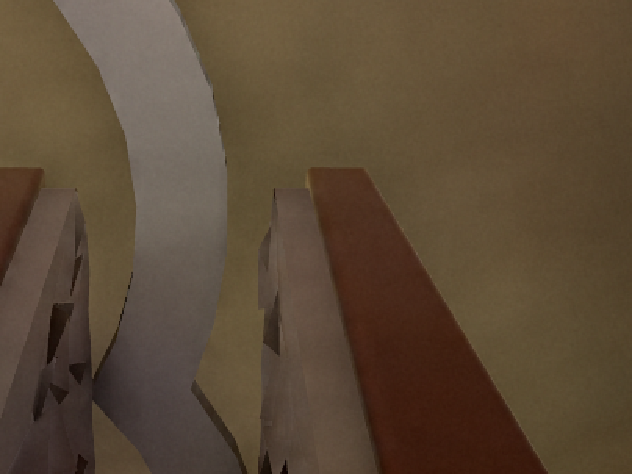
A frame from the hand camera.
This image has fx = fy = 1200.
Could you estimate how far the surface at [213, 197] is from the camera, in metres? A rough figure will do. 0.07 m
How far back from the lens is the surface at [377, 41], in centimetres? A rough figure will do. 12 cm
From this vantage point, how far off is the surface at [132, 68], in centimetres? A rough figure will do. 6 cm
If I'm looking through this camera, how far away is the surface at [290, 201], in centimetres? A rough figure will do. 7 cm
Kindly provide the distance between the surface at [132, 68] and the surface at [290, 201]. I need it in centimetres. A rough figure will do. 1 cm
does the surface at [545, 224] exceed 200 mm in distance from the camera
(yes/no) no
